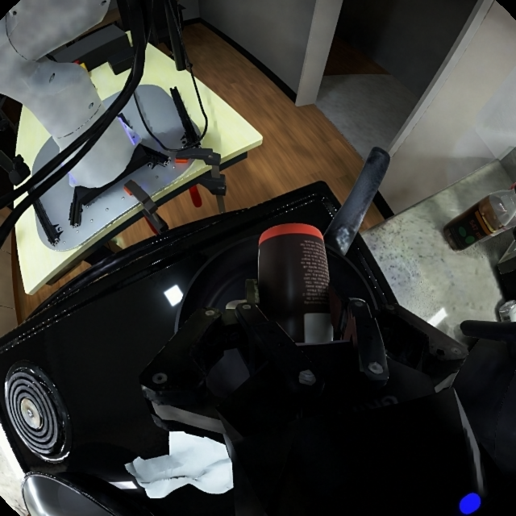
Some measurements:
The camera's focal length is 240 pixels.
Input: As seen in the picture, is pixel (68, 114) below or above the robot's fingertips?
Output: In the picture, pixel (68, 114) is above the robot's fingertips.
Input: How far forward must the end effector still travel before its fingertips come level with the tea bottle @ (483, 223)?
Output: Still 130 mm.
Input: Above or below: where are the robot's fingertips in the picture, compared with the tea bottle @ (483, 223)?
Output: In the picture, the robot's fingertips are below the tea bottle @ (483, 223).
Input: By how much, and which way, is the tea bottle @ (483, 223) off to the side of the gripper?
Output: 393 mm right, approximately.
